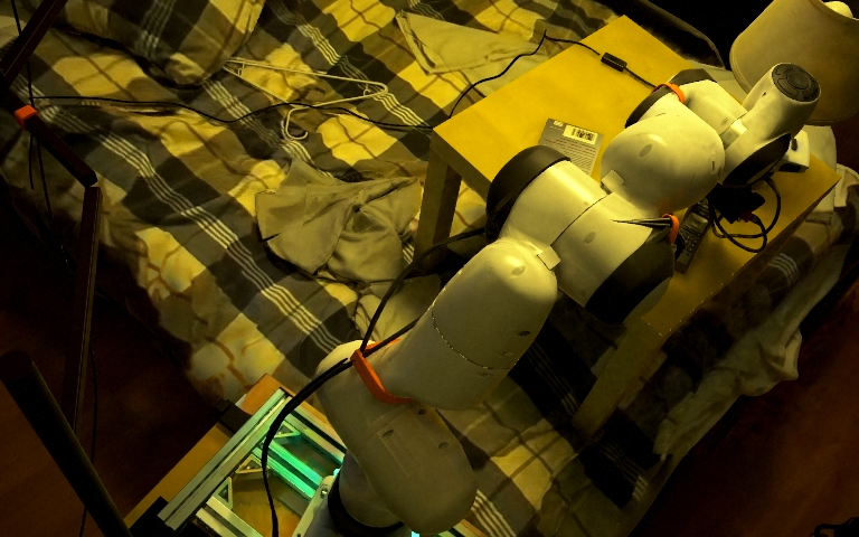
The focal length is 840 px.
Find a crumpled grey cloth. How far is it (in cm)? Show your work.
Pixel: (320, 212)
Edges: (256, 213), (399, 237)
Size in the image = √((399 − 256)² + (237 − 213)²) = 145 px
Physical size ≈ 32.1 cm
Distance = focal length × physical size ÷ size in the image = 840 × 32.1 ÷ 145 = 186.0 cm
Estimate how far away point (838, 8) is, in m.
1.26
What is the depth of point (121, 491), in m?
2.15
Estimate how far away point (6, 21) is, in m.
2.13
